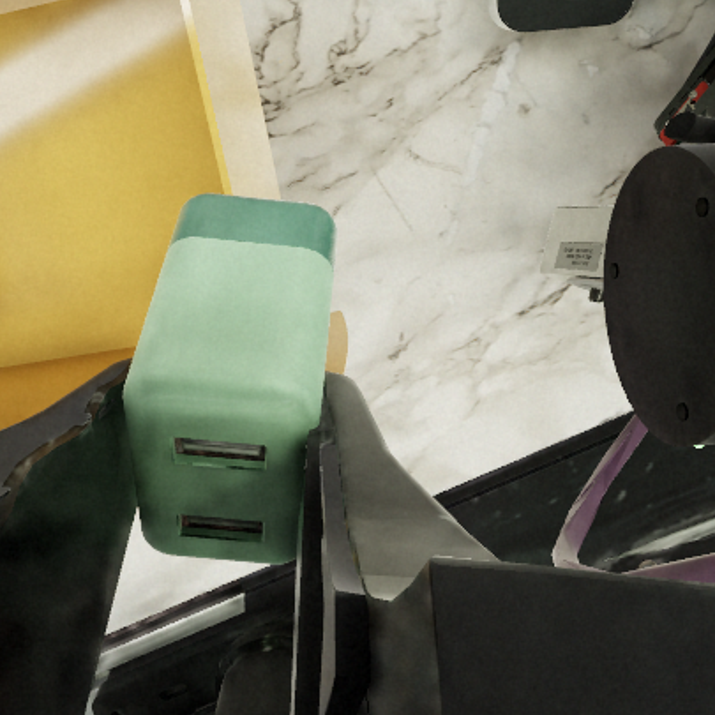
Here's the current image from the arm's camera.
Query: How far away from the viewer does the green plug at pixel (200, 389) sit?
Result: Roughly 11.5 cm.
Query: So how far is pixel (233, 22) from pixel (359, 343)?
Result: About 18.2 cm apart.
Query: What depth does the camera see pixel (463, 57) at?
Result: Looks like 35.3 cm.
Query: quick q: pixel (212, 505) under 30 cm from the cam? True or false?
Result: true
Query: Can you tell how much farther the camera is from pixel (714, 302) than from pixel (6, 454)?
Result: About 5.5 cm further away.
